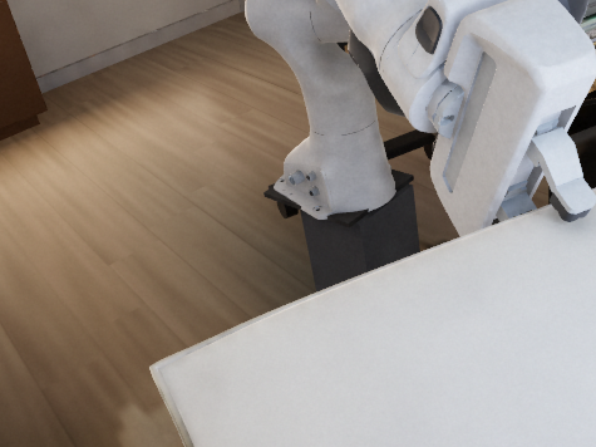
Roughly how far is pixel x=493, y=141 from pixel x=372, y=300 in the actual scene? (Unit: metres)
Approximately 0.132 m.

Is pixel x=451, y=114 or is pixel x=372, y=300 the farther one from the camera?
Pixel x=451, y=114.

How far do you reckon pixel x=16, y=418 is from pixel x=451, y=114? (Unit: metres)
Approximately 1.739 m.

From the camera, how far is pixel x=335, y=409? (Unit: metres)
Approximately 0.401 m.

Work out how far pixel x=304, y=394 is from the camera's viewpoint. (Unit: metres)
Approximately 0.411 m.

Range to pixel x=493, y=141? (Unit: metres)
Approximately 0.499 m.

